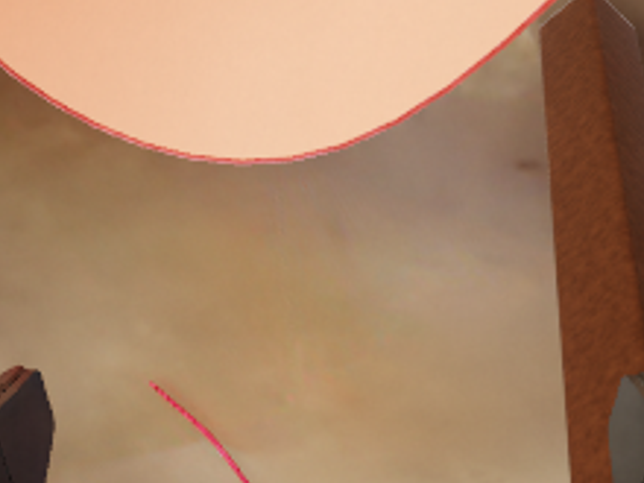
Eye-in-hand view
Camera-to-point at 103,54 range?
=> About 25.1 cm
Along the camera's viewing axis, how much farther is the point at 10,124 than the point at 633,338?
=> About 24.6 cm
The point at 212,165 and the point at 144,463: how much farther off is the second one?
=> About 12.4 cm
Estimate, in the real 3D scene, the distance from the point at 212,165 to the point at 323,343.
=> About 11.4 cm
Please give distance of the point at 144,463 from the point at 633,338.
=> About 42.1 cm
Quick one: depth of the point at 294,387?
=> About 67.8 cm
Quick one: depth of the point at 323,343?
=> About 65.7 cm
